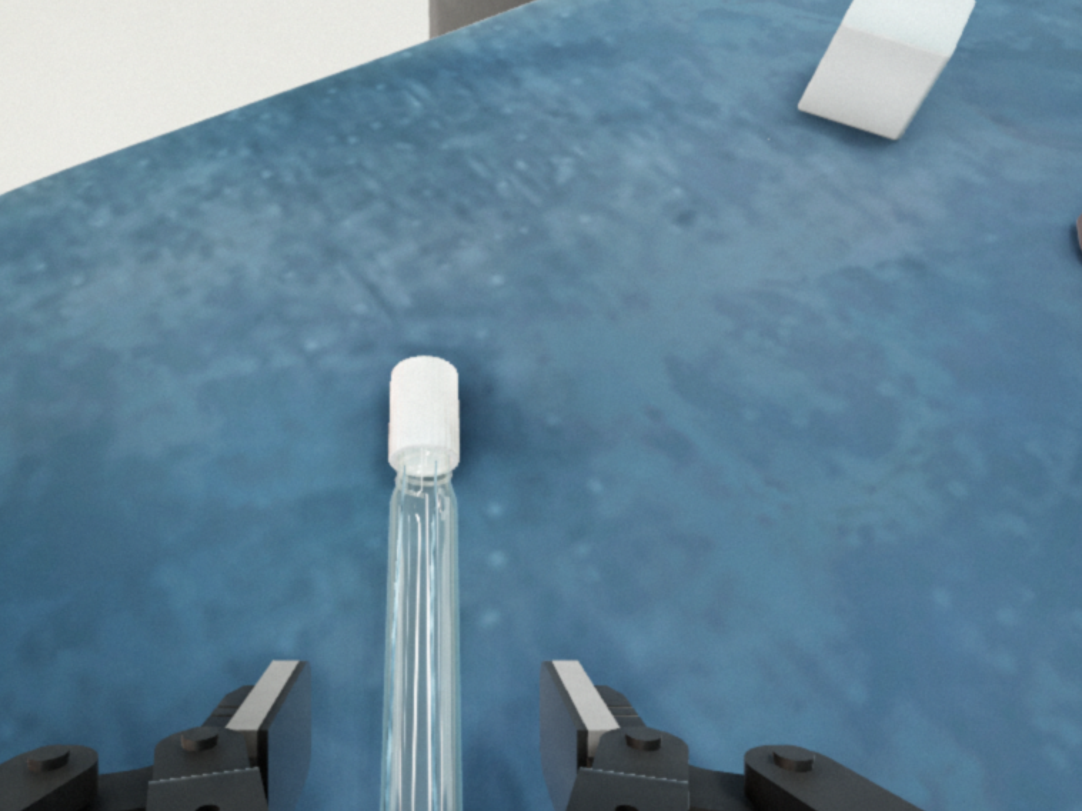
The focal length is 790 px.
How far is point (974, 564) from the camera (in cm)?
20.2
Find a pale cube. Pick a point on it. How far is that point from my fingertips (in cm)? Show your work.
Where the fingertips would meet: at (425, 720), depth: about 15.0 cm
Pale cube: at (862, 80), depth: about 27.5 cm
Ahead = object depth - fingertip depth = 27.5 - 15.0 = 12.5 cm
Right of the fingertips: about 15.1 cm
Down from the fingertips: about -17.5 cm
Distance = sqrt(ahead^2 + right^2 + down^2) = sqrt(12.5^2 + 15.1^2 + (-17.5)^2) = 26.3 cm
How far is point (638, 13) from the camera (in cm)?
32.6
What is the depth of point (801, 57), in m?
0.31
